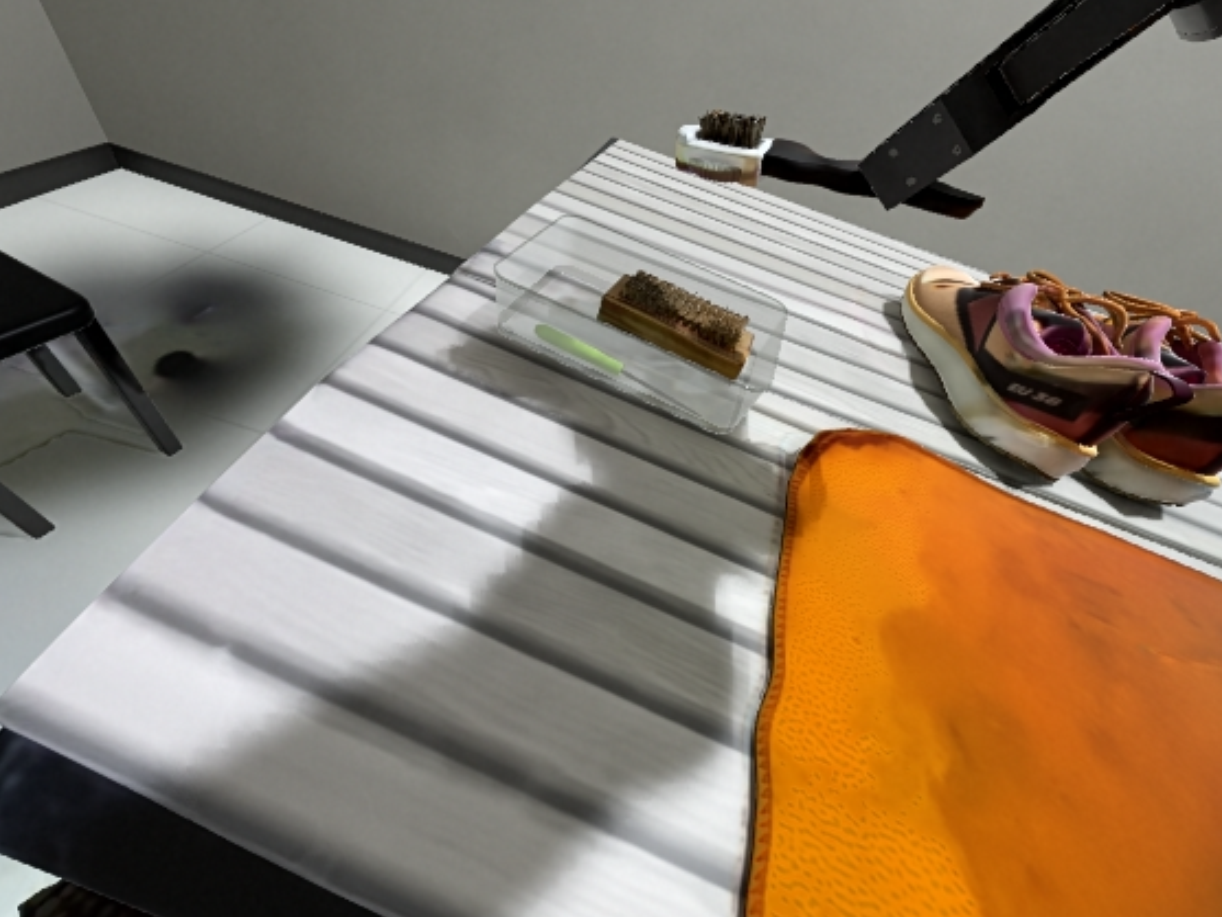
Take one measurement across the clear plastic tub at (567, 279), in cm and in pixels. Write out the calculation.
Real span ≈ 18.4 cm
Edges: (504, 255), (773, 379)
Apparent span = sqrt((773 - 504)^2 + (379 - 255)^2) = 296 px
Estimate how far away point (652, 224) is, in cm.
47.4
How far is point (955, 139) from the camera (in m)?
0.182
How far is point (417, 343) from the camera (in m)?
0.281
